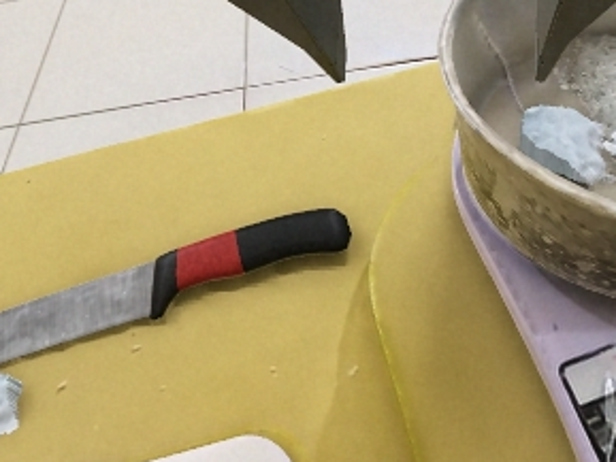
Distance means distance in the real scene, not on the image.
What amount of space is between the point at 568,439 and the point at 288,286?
157mm

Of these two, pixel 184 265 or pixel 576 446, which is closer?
pixel 576 446

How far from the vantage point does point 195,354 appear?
1.097 ft

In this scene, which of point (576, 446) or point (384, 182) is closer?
point (576, 446)

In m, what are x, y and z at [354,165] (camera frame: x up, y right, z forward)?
(0.043, 0.031, 0.378)

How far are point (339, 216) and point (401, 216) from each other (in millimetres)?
37

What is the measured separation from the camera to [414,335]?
313 mm

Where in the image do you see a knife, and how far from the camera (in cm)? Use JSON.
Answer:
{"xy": [133, 297], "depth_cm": 35.4}

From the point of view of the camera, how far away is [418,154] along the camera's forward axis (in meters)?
0.37

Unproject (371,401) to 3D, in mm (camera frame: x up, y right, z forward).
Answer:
(-79, 33, 301)

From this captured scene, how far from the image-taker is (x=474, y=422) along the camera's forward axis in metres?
0.29

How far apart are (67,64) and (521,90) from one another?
0.73 metres

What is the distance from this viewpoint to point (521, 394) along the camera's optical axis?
287mm

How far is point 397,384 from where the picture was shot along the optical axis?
0.30m

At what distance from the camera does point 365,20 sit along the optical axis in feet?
2.64

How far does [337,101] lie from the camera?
1.346ft

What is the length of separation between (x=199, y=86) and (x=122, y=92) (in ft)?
0.35
